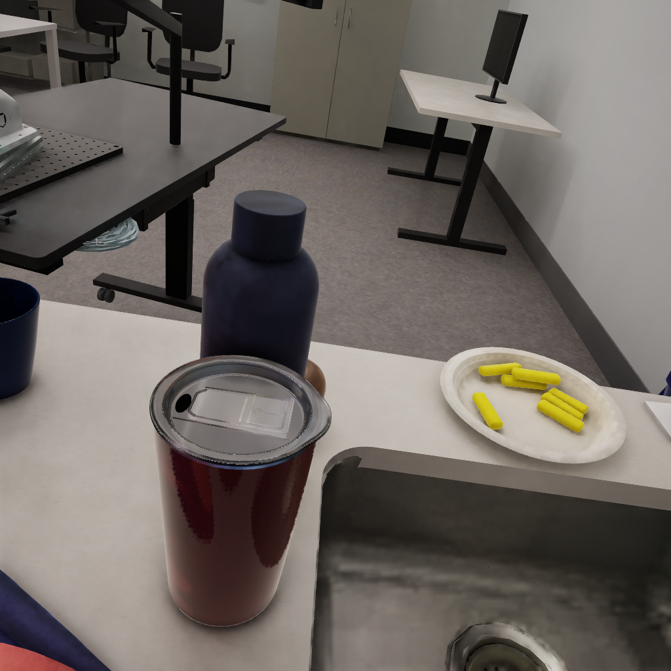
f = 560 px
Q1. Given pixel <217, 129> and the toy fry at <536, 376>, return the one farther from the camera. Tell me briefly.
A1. The more distant is pixel <217, 129>.

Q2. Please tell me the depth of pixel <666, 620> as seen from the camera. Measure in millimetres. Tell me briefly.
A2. It's 561 millimeters away.

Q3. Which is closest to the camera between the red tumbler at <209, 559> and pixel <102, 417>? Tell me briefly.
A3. The red tumbler at <209, 559> is closest.

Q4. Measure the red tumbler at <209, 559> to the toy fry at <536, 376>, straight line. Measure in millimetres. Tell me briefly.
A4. It comes to 414 millimeters.

